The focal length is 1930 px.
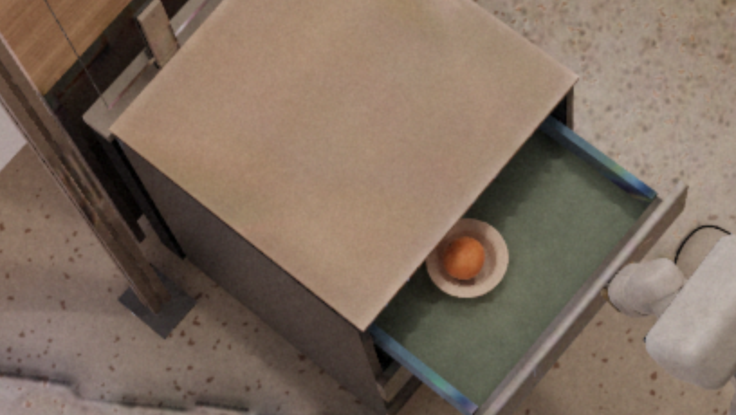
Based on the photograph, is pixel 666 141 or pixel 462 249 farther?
pixel 666 141

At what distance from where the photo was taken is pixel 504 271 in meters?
3.60

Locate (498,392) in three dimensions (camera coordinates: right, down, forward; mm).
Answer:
(238, 336, 3523)

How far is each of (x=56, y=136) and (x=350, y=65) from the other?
57.6 cm

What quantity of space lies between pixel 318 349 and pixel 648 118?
96.7 centimetres

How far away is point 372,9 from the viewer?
362.4 centimetres

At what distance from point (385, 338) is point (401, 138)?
370mm

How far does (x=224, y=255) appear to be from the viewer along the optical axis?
3.85 metres

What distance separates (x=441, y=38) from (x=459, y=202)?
0.33m

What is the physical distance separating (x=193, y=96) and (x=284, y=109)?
174 millimetres

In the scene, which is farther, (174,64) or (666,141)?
(666,141)

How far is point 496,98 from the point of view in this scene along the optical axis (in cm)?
354.1

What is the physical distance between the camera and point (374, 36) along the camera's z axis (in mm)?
3605

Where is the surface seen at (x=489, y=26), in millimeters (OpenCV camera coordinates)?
(226, -337, 3590)

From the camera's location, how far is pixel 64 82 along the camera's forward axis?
3.64 meters

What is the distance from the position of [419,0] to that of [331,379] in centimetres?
100.6

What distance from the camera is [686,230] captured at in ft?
14.06

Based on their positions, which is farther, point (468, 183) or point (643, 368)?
point (643, 368)

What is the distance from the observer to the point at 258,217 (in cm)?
350.8

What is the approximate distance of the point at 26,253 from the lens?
4.42 m

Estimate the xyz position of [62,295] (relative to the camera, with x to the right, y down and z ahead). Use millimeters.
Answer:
(-696, 199, 4373)
